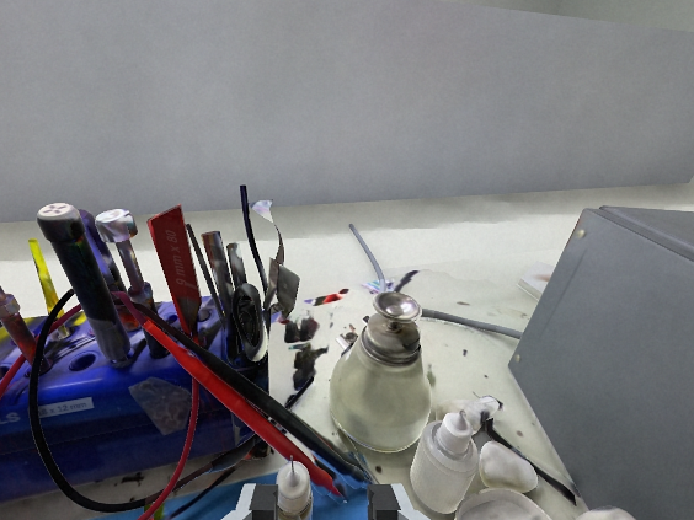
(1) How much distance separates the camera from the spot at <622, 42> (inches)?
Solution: That's 32.8 in.
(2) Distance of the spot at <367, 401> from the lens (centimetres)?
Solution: That's 22.4 cm.
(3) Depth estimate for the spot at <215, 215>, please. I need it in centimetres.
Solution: 61.4 cm from the camera.
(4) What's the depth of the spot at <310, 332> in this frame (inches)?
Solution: The spot at <310, 332> sits about 13.4 in away.
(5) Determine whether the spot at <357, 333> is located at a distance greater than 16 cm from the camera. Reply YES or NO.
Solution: YES
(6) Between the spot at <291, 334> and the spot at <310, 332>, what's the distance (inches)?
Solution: 0.9 in
